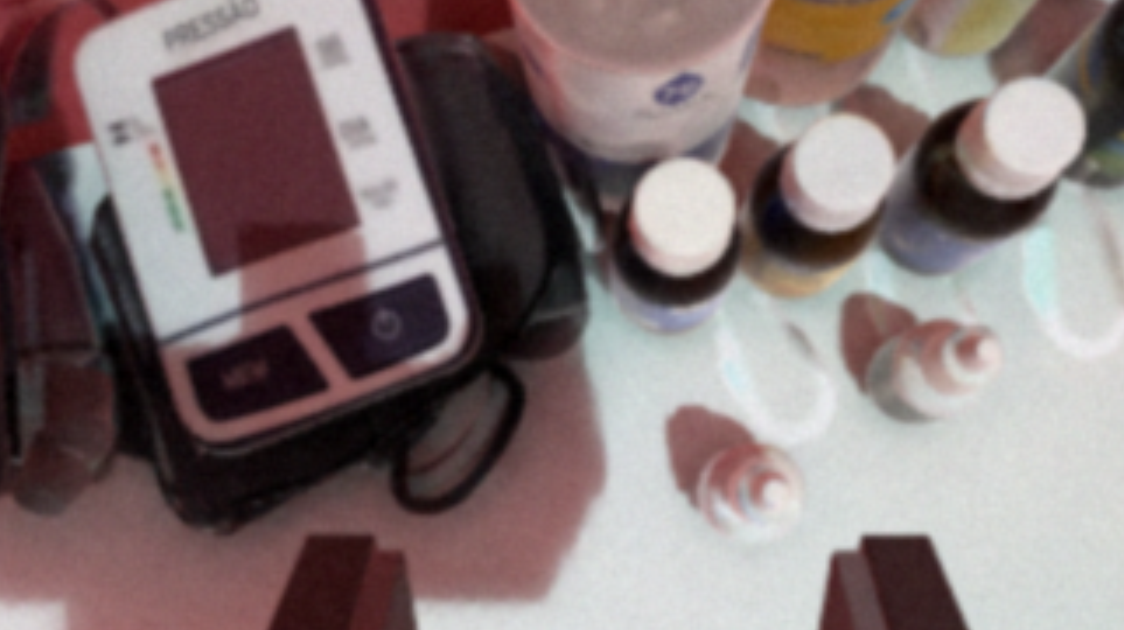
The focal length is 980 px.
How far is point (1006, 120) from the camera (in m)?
0.25
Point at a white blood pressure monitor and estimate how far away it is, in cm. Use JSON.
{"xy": [204, 96], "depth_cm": 28.8}
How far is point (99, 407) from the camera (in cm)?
30.8
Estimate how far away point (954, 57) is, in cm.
34.3
